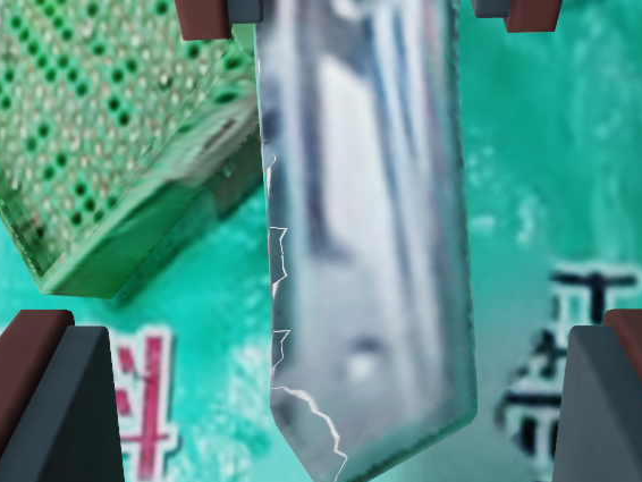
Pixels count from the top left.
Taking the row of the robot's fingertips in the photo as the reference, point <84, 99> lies above it.
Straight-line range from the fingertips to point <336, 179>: 0.9 inches.
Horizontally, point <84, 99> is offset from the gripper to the left.
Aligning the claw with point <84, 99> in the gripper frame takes 2.2 inches left and 0.5 inches down.
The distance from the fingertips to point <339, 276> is 0.5 inches.
